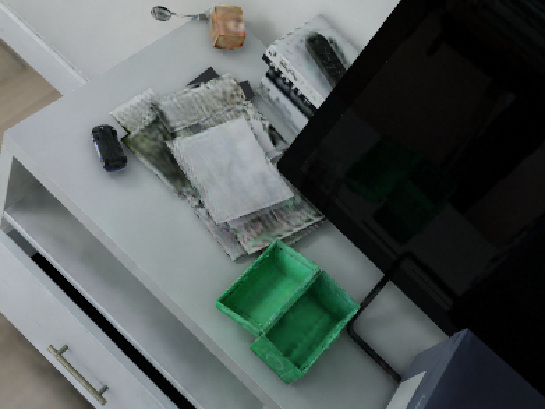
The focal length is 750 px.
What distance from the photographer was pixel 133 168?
108.4 cm

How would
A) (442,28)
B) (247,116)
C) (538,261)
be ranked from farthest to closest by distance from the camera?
(247,116), (538,261), (442,28)

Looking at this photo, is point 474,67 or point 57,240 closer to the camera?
point 474,67

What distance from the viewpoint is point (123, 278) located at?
1222mm

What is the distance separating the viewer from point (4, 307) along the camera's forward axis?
137.9 cm

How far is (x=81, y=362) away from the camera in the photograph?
1.29 meters

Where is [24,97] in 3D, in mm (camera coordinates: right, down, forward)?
(-568, -246, 1767)

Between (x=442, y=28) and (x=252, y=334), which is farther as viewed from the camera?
(x=252, y=334)

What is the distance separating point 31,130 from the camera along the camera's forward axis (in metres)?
1.05

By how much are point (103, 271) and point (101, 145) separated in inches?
9.77

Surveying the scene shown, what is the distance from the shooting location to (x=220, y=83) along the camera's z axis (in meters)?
1.21

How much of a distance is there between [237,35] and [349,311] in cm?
48.7

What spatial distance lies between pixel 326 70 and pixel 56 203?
488mm

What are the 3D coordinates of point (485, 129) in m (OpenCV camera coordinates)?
(0.249, -0.088, 0.862)

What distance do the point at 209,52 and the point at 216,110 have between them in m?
0.12

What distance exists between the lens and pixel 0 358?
1.48 meters

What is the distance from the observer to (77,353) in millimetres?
1280

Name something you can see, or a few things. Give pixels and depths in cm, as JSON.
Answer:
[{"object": "green open box", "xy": [269, 288], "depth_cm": 106.2}, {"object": "white paper sheet", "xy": [230, 183], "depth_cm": 110.9}]
